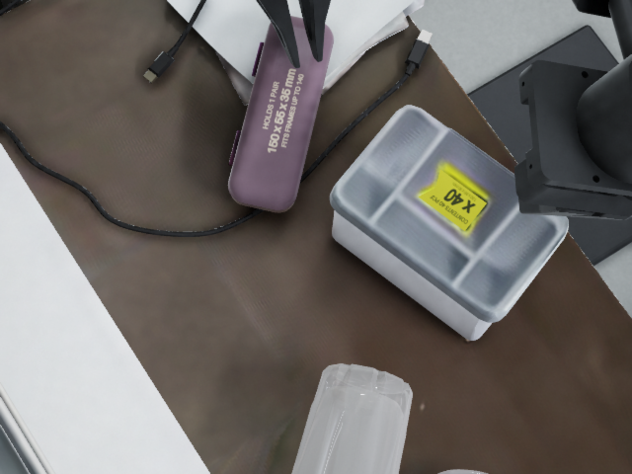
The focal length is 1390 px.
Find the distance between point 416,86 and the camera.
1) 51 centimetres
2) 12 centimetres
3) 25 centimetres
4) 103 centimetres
4
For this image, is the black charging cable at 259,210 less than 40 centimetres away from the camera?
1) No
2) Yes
1
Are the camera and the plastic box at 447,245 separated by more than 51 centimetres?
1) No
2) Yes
2
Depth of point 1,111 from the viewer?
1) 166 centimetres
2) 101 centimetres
2
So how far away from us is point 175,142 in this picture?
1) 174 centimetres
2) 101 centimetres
2
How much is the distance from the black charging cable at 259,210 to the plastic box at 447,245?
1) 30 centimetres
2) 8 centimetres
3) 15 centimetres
3
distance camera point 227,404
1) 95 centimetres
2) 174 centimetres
1
